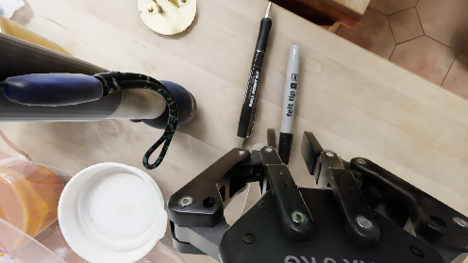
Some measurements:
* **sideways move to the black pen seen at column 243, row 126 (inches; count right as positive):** -1.6
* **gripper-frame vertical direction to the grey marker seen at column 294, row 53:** up
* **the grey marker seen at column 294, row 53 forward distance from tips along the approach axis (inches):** 1.3
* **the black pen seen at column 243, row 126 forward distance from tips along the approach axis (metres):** 0.006
